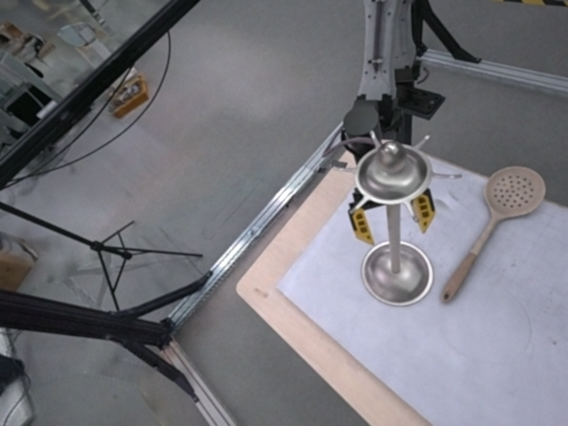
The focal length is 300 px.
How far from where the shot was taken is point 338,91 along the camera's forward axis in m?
1.902

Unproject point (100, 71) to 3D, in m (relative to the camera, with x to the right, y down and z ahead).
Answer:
(-0.492, -0.377, 0.803)

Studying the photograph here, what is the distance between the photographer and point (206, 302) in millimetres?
1527

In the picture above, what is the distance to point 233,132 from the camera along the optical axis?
2.053 metres

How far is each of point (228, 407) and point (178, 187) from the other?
1.306 meters

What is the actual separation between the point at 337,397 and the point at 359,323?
691 mm

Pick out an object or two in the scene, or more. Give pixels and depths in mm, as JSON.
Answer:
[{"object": "light stand", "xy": [98, 249], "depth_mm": 1389}, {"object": "silver metal utensil stand", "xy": [411, 172], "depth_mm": 328}, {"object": "brown slotted spoon", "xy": [496, 211], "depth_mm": 650}]

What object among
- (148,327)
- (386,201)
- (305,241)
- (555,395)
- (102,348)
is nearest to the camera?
(386,201)

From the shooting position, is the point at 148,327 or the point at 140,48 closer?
the point at 140,48

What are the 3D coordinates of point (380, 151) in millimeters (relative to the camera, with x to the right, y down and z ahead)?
(101, -64, 313)

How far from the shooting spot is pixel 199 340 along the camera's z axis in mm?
1444

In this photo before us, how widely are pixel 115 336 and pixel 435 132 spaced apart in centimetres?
175.7

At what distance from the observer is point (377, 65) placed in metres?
0.523

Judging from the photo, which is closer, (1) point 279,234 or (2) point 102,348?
(1) point 279,234

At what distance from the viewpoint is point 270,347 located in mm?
1319

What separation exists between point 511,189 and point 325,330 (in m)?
0.503

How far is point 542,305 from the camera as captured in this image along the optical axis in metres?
0.558

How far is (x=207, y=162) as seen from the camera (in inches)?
78.73
